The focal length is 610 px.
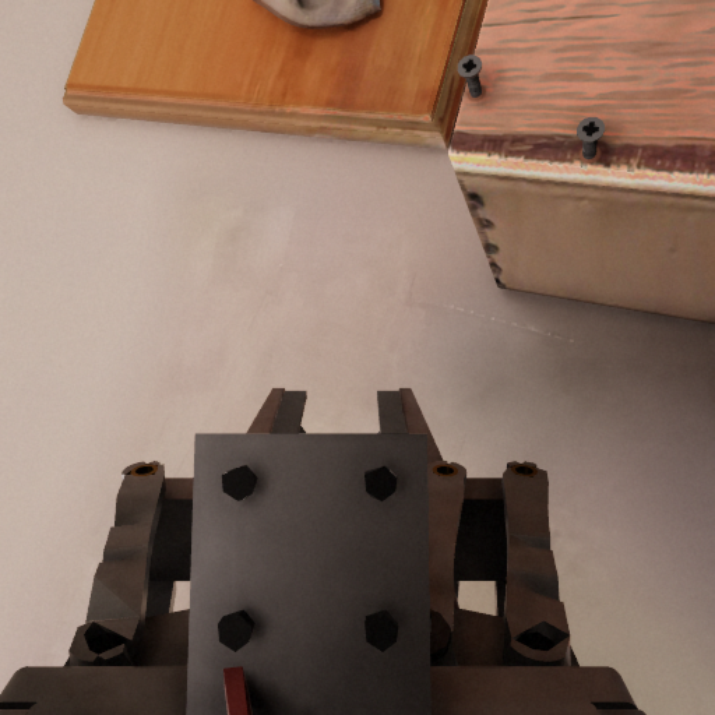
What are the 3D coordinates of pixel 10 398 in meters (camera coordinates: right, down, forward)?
(-0.243, 0.029, 0.428)

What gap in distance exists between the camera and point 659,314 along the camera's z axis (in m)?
0.30

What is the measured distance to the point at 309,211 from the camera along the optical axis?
378 millimetres

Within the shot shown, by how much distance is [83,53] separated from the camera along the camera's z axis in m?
0.44

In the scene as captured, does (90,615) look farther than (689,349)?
No

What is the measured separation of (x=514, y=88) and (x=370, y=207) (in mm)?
178

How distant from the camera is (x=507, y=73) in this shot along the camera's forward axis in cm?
19.4

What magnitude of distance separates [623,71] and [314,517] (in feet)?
0.57

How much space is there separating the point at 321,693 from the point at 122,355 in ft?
1.22

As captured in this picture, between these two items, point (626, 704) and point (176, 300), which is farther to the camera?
point (176, 300)

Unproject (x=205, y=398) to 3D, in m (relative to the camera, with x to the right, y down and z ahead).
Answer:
(-0.093, 0.025, 0.377)

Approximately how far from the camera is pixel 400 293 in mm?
348

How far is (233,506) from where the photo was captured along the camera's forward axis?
0.07m

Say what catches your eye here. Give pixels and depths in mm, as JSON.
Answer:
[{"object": "screw", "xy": [592, 133], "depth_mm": 168}, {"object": "light wooden box", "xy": [588, 225], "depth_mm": 220}]

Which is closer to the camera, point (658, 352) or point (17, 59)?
point (658, 352)

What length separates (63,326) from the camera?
1.394 ft

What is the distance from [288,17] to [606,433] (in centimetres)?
29.9

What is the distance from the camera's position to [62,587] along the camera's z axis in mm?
384
